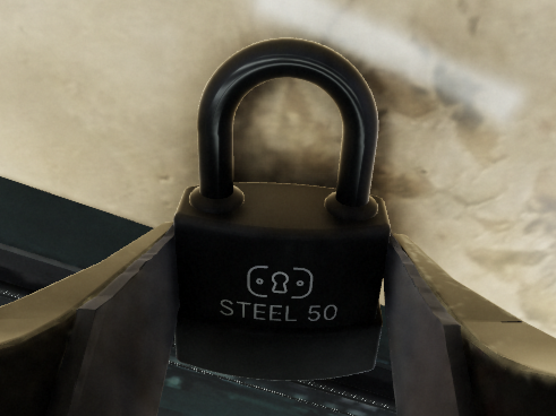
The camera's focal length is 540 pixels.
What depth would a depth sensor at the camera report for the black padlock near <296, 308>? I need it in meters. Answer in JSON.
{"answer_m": 0.137}
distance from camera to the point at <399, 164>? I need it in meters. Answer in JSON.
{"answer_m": 0.145}
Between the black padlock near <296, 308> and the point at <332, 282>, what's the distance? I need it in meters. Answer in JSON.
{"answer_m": 0.012}
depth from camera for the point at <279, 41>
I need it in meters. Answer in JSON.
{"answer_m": 0.115}
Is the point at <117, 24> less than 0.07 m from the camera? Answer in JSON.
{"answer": false}
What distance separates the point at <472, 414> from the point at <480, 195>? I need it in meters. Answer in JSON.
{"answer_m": 0.084}
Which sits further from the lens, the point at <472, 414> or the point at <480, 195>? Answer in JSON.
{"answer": "point at <480, 195>"}
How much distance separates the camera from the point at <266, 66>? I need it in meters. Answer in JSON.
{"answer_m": 0.115}
